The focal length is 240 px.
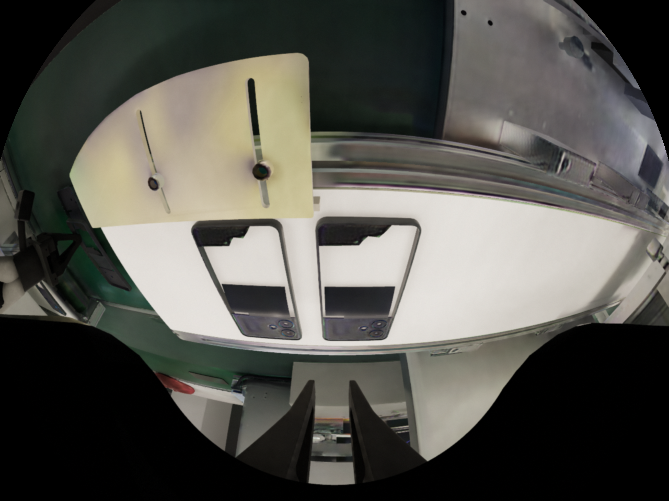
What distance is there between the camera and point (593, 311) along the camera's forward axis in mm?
307

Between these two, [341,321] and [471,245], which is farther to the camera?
[341,321]

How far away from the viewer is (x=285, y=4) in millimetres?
131

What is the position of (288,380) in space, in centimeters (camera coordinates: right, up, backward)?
(-14.2, -39.9, -65.1)

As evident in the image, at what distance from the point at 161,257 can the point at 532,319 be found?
0.509 meters

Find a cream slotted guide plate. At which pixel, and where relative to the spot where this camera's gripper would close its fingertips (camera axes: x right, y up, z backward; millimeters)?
(182, 137), offset (-89, 145, 9)

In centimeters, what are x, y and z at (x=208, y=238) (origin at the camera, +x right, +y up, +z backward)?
(-10.0, 1.0, -17.1)

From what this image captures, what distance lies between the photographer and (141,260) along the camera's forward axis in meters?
0.199

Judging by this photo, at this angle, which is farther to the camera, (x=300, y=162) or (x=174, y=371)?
(x=174, y=371)

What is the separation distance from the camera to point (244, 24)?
0.141 meters

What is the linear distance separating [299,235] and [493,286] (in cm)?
21.1

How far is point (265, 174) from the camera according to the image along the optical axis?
0.128m

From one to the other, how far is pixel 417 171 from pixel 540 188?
123mm

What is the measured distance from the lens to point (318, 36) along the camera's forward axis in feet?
0.511

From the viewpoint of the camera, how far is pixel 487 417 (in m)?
0.011

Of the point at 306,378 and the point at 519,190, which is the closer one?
the point at 519,190

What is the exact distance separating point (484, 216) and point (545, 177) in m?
0.069

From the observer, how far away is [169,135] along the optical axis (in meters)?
0.109
